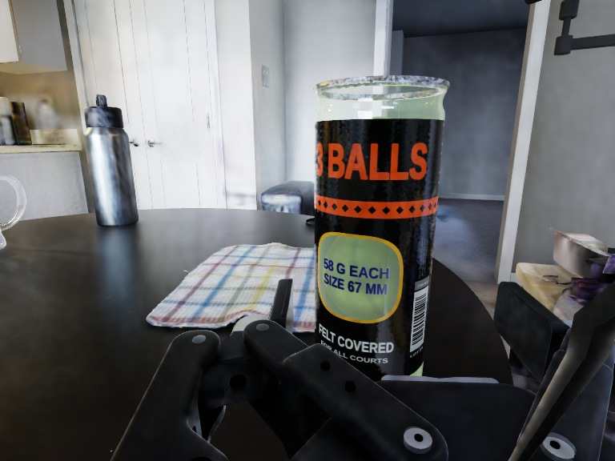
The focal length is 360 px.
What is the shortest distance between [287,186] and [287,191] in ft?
0.296

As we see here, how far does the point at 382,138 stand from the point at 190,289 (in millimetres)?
354

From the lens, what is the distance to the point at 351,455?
0.235 ft

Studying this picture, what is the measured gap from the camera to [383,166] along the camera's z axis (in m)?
0.182

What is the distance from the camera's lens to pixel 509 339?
14.2cm

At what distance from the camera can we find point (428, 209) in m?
0.197

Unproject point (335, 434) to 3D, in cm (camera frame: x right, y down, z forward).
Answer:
(0.6, 4.4, 7.7)

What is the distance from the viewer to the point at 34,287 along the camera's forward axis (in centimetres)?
47.1

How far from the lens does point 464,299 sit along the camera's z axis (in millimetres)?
431

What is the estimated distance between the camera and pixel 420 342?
22.0 cm

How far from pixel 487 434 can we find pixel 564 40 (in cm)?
94.2

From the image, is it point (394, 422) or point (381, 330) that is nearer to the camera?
point (394, 422)

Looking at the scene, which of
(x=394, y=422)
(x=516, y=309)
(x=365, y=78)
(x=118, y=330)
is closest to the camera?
(x=394, y=422)

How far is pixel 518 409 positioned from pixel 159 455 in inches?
3.07

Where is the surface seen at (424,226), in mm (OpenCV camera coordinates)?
(64, -2, 197)

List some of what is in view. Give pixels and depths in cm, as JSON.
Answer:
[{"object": "gray water bottle", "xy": [114, 191], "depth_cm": 77.3}, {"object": "white headset", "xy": [584, 250], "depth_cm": 52.2}, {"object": "clear glass mug", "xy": [14, 181], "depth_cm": 62.3}]

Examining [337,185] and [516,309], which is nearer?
[516,309]

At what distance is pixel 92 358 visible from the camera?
12.53 inches
